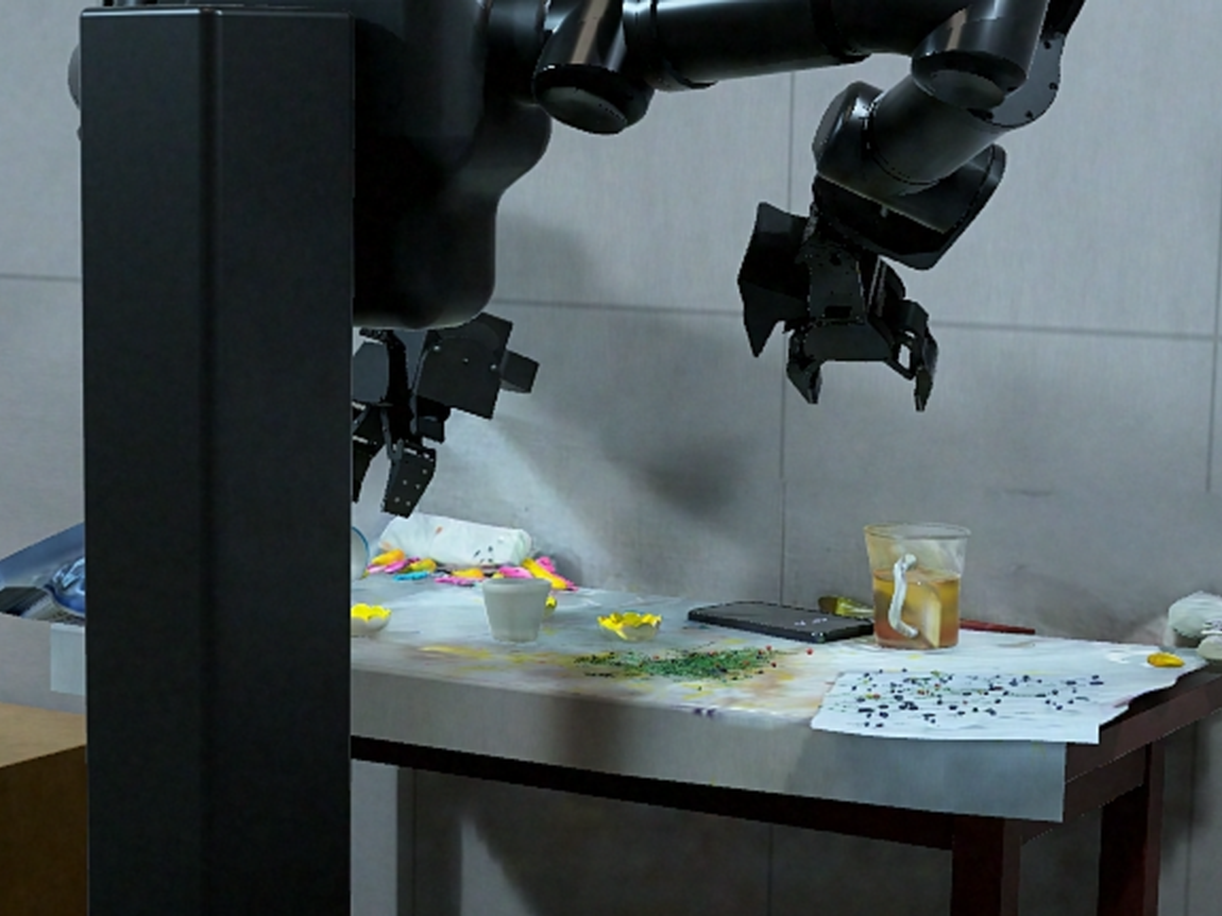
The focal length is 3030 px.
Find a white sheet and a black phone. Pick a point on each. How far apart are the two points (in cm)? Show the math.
White sheet: pixel (844, 704), depth ≈ 230.3 cm
Black phone: pixel (810, 632), depth ≈ 260.1 cm
Offset in the image plane ≈ 5.4 cm
Depth offset = 260.1 - 230.3 = 29.8 cm
Distance = √(offset in the image plane² + depth offset²) = √(5.4² + 29.8²) = 30.3 cm
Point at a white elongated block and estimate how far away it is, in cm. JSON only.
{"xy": [443, 540], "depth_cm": 292.3}
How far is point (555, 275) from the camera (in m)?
2.868
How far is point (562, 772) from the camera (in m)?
2.462
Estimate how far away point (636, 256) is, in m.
2.817
